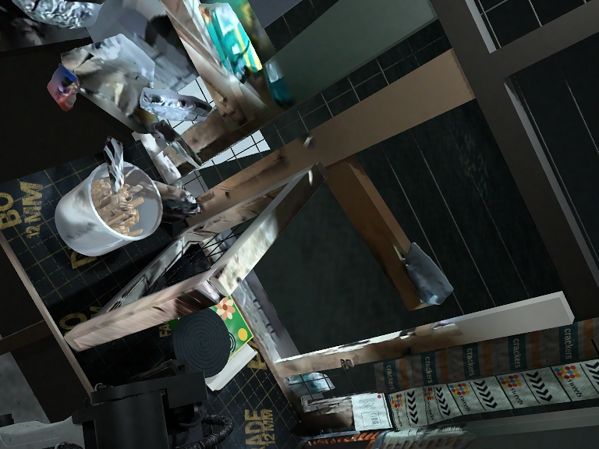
Could you estimate how far the blue-grey packet near (425, 275) is from the camera?
A. 0.573 m
B. 0.928 m
C. 0.353 m
D. 0.218 m
B
How far is the turquoise pack near (245, 64) from me, looking through this camera?
A. 0.354 m
B. 0.926 m
C. 0.573 m
B
For this image, determine the depth of the spot at (392, 362).
A. 0.494 m
B. 0.346 m
C. 1.006 m
D. 0.705 m
C
depth check: the spot at (172, 341) vs the spot at (157, 315), which is farther
A. the spot at (157, 315)
B. the spot at (172, 341)
B
